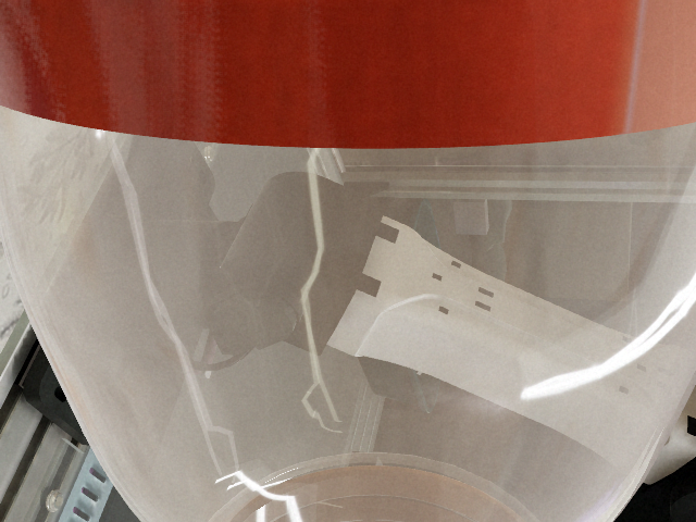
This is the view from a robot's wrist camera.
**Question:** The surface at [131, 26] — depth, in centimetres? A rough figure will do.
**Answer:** Depth: 4 centimetres.

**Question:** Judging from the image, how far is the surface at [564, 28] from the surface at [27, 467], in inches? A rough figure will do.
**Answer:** Estimated: 17 inches.

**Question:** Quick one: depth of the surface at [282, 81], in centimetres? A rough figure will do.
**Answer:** Roughly 3 centimetres from the viewpoint.

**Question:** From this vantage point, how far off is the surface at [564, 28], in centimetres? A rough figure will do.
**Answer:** 3 centimetres.

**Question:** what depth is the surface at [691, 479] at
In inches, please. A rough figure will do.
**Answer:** Estimated at 16 inches.

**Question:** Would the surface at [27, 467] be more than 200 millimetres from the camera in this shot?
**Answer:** Yes

